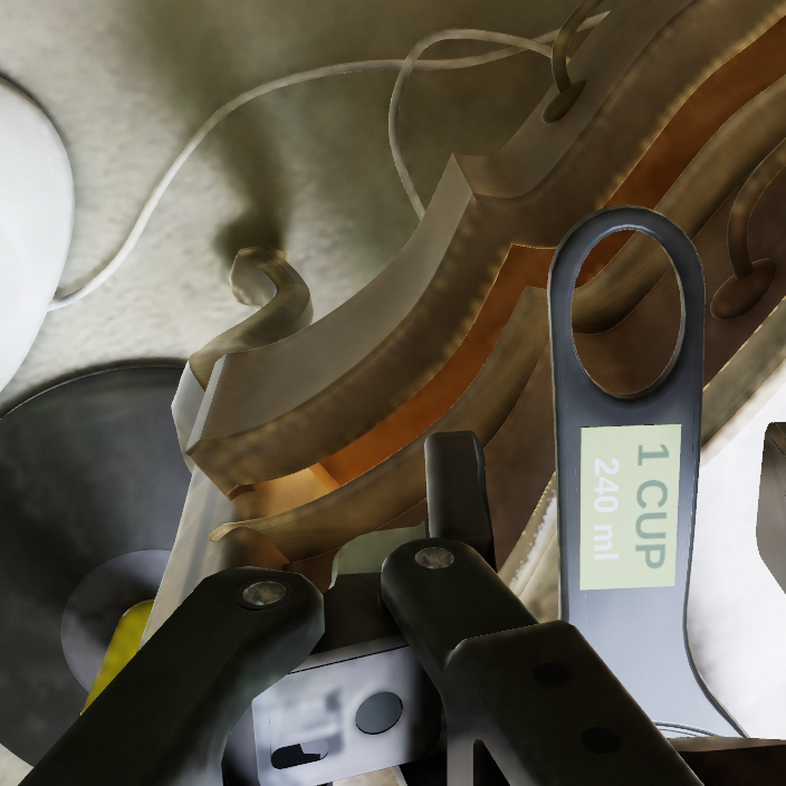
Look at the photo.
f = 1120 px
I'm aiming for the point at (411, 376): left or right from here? It's left for the point at (411, 376).
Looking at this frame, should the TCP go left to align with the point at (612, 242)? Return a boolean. False
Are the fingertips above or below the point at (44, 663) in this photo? In the photo, the fingertips are above the point at (44, 663).
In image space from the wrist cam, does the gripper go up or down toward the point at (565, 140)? Up in the wrist-cam view.
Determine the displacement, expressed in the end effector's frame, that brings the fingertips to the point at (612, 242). Shift 51 mm to the right, 17 mm down and 246 mm forward.
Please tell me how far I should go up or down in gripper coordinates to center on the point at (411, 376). The gripper's vertical error to the point at (411, 376), expressed in its own frame, is 41 mm down.
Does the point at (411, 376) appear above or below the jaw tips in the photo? The point at (411, 376) appears above the jaw tips in the photo.
